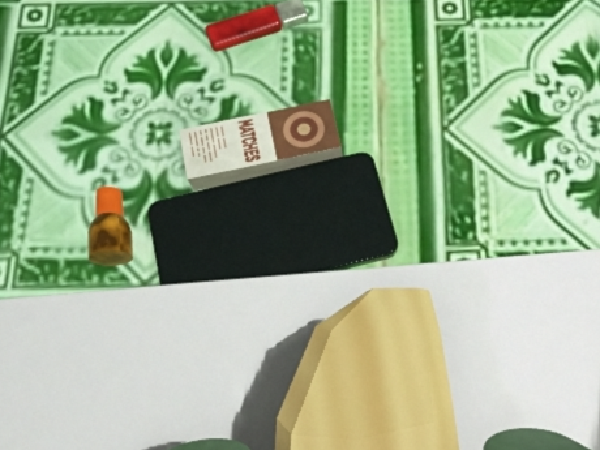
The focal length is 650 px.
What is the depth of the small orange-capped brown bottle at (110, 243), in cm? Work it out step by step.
Physical size ~ 4.7 cm
Opposite edges: (110, 212), (110, 266)
Size in pixels = 266 - 212 = 54 px
Depth = focal length * physical size / size in pixels = 650 * 4.7 / 54 = 56.6 cm
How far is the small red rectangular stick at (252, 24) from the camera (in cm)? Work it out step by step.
Physical size ~ 10.1 cm
Opposite edges: (208, 39), (304, 8)
Size in pixels = sqrt((304 - 208)**2 + (39 - 8)**2) = 101 px
Depth = focal length * physical size / size in pixels = 650 * 10.1 / 101 = 65.0 cm
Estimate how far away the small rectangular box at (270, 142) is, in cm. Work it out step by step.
Physical size ~ 14.4 cm
Opposite edges: (184, 161), (337, 129)
Size in pixels = sqrt((337 - 184)**2 + (161 - 129)**2) = 156 px
Depth = focal length * physical size / size in pixels = 650 * 14.4 / 156 = 60.0 cm
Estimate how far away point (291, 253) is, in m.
0.583
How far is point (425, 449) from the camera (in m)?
0.140
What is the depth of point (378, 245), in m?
0.584
